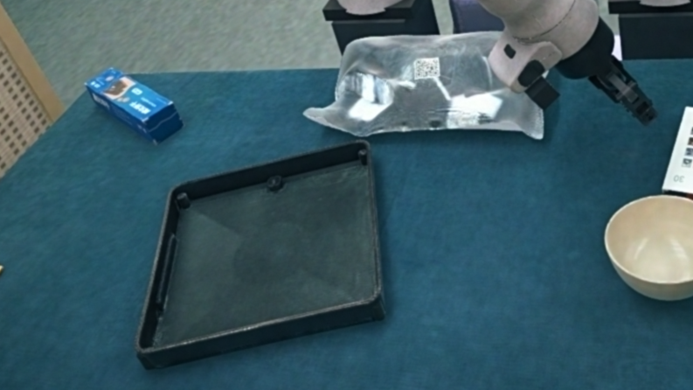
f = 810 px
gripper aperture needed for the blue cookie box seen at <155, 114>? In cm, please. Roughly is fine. Just about 7 cm.
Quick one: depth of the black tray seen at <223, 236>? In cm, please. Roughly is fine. It's roughly 105 cm from the lens.
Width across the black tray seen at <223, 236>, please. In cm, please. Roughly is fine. Maybe 28 cm.
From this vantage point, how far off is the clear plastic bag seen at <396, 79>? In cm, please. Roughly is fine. Depth: 114 cm.
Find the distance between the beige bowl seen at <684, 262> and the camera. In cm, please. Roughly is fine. Estimated at 85 cm.
